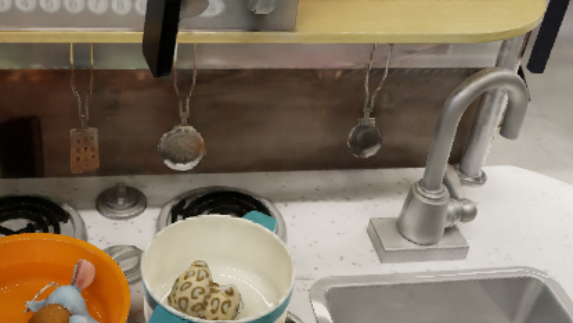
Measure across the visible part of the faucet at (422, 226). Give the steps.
Physical size ≈ 8.7 cm
Edges: (372, 245), (455, 214)
Size in the image = √((455 - 372)² + (245 - 214)²) = 89 px
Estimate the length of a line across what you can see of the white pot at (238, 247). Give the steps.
Physical size ≈ 11.6 cm
Edges: (144, 296), (294, 284)
Size in the image = √((294 - 144)² + (296 - 284)²) = 150 px
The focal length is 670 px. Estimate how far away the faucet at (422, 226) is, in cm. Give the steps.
Distance = focal length × physical size / size in the image = 670 × 8.7 / 89 = 65.5 cm
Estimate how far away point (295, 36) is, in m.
0.508
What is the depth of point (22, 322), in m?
0.542
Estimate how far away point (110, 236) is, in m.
0.667
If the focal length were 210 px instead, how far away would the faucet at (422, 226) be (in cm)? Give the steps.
Distance = focal length × physical size / size in the image = 210 × 8.7 / 89 = 20.5 cm
